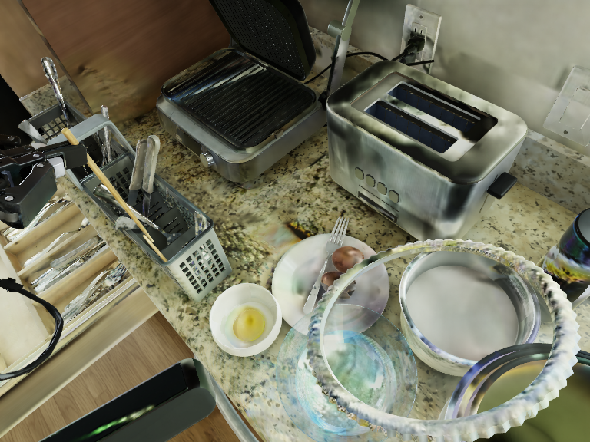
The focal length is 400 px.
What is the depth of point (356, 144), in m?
0.631
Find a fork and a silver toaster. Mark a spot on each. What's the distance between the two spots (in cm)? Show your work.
Fork: pixel (313, 294), depth ≈ 64.0 cm
Silver toaster: pixel (447, 155), depth ≈ 55.3 cm
Gap across the image ≈ 27.8 cm
Depth gap = 64.0 - 55.3 = 8.7 cm
Straight-line distance = sqrt(gap across the image^2 + depth gap^2) = sqrt(27.8^2 + 8.7^2) = 29.1 cm
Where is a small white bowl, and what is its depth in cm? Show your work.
Location: (232, 328)
Opposite edges: (218, 346), (271, 293)
Size in the image = sqrt((271 - 218)^2 + (346 - 293)^2) = 75 px
Real size ≈ 11.3 cm
Depth = focal length * real size / size in the image = 400 * 11.3 / 75 = 60.3 cm
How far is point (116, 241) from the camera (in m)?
0.762
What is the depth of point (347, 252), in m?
0.636
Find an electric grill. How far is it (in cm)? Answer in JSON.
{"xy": [200, 106], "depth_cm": 83.7}
